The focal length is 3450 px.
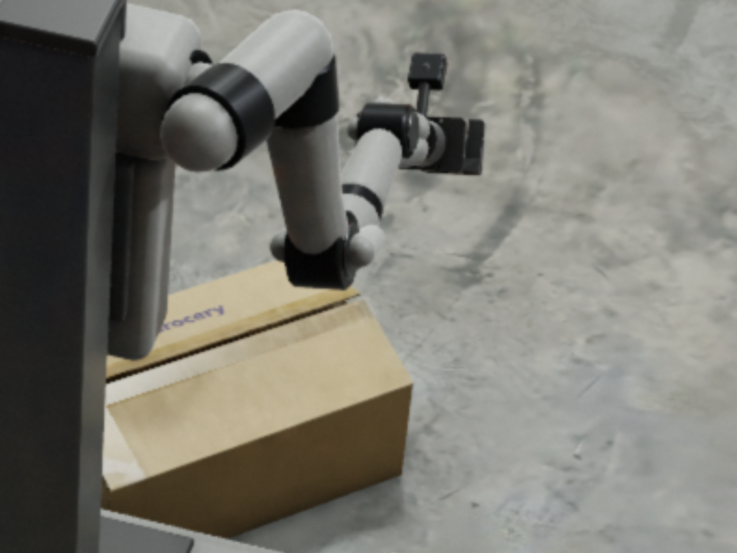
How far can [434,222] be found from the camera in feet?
16.543

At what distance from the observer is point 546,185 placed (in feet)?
16.817

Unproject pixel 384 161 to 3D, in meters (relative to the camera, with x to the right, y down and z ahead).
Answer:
(0.018, -0.132, 3.944)

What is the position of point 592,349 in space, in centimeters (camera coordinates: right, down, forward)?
(31.6, 10.2, 486.7)

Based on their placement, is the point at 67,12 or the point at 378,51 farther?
the point at 378,51

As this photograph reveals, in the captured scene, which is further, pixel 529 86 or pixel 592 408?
pixel 529 86

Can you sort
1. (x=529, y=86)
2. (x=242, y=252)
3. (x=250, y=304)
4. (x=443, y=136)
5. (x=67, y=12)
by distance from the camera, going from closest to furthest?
1. (x=67, y=12)
2. (x=443, y=136)
3. (x=250, y=304)
4. (x=242, y=252)
5. (x=529, y=86)

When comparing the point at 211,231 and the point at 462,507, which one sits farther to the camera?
the point at 211,231

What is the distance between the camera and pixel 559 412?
476.5 cm

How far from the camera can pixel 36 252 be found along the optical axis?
3507 mm

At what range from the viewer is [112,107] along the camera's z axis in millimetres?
3458

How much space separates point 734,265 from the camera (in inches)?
197.84

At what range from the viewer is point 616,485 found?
15.318 feet

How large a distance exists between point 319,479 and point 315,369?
15.3 cm

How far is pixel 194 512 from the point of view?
14.632 ft

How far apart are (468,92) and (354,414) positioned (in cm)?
91.2

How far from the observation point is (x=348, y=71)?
208.24 inches

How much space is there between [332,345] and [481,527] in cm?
31.7

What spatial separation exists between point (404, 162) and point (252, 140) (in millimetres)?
611

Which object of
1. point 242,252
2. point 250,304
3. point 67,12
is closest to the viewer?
point 67,12

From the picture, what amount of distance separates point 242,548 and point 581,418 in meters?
0.695

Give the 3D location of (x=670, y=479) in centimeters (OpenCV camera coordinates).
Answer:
(41.1, 27.5, 468.5)

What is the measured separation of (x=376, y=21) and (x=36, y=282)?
193.1 centimetres
